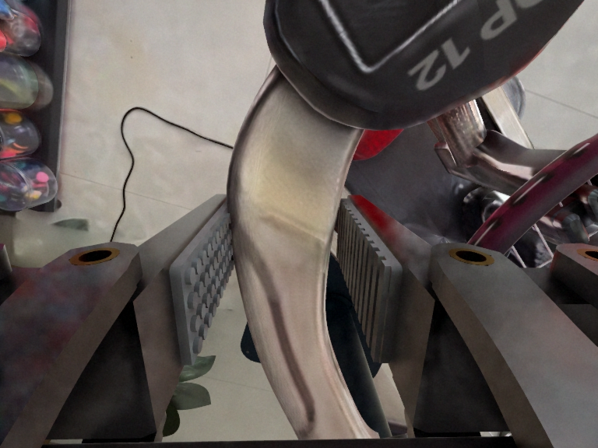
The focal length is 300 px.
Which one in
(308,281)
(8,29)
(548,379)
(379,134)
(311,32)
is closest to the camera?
(548,379)

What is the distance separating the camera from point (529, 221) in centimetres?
7.2

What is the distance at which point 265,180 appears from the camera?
0.089 meters

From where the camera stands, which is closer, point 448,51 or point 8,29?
point 448,51

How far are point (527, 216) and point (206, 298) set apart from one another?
7.8 cm

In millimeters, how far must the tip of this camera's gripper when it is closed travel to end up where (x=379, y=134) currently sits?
154

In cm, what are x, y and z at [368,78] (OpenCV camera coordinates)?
(1.8, -3.7, 7.6)

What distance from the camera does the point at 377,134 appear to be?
0.224m

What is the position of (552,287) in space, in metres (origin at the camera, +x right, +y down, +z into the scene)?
(0.038, 0.010, 0.045)

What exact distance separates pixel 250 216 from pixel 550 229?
0.270ft

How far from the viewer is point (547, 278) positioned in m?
0.048

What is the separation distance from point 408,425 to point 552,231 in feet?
0.213

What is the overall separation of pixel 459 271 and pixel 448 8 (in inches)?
2.69

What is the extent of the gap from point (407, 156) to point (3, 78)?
1.140 meters

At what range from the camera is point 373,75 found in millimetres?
76

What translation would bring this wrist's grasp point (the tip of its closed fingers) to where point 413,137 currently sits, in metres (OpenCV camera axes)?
(0.106, -0.079, 0.162)

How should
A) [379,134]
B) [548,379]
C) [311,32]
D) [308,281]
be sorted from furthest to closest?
[379,134] → [308,281] → [311,32] → [548,379]

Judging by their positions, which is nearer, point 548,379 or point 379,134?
point 548,379

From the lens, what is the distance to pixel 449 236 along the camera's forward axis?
0.298 metres

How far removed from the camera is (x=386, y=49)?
74 mm

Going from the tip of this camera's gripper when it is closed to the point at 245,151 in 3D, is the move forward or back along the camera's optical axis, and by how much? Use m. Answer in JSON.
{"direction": "back", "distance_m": 0.017}

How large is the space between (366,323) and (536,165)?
0.077 m

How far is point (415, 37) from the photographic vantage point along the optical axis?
0.240ft

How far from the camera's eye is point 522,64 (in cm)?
7.6

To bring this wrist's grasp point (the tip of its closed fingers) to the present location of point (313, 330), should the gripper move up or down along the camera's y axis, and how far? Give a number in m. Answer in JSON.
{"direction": "down", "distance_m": 0.036}

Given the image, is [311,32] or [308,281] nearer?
[311,32]

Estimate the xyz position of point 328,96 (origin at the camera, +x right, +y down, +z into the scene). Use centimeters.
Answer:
(0.8, -3.4, 7.9)
